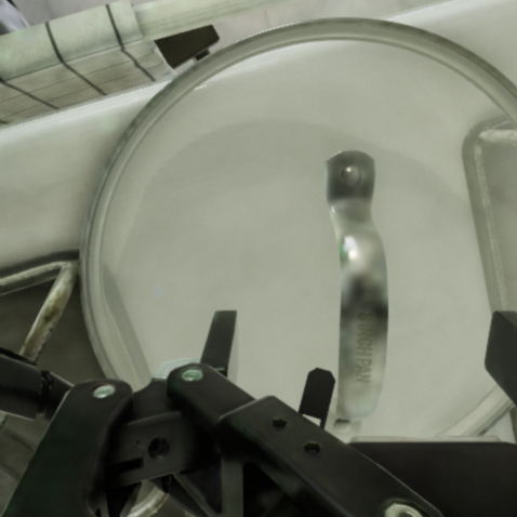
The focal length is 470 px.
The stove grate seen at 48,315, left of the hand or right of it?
left
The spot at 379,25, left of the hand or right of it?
right
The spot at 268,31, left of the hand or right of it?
left
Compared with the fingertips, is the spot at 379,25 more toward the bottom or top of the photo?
top
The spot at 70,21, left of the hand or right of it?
left
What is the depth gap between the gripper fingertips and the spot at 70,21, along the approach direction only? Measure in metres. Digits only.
0.182
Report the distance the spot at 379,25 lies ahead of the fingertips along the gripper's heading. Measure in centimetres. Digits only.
3.2
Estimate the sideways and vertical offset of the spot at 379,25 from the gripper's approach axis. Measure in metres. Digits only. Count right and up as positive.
[0.011, 0.100]
